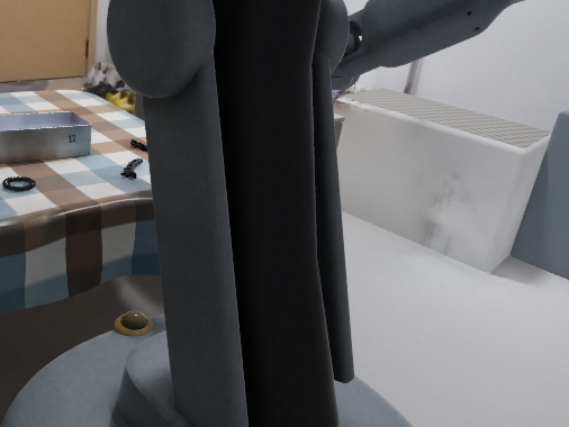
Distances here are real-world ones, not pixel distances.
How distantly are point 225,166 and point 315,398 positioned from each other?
29.0 centimetres

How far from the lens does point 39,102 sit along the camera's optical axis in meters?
1.39

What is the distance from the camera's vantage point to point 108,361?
0.85 m

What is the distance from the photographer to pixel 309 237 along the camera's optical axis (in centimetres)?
69.2

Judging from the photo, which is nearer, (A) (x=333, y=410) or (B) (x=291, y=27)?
(B) (x=291, y=27)

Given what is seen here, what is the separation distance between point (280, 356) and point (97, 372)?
12.53 inches

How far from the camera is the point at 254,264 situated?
0.64m

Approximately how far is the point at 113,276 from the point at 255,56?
0.57 m

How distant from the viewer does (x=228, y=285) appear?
602mm

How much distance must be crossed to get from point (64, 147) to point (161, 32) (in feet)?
2.09

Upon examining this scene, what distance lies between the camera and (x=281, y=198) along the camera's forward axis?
64.5 cm

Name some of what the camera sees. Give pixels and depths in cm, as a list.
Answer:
- open rectangular box [15,134]: 100.4 cm

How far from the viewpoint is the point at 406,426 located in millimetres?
895

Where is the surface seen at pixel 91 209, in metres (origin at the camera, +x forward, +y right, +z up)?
(0.917, -0.317, 0.006)

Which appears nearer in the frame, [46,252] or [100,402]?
[100,402]

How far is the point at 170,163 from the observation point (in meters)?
0.61

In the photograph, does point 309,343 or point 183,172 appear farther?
point 309,343

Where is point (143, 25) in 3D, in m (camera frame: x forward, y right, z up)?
(0.550, -0.140, 0.188)
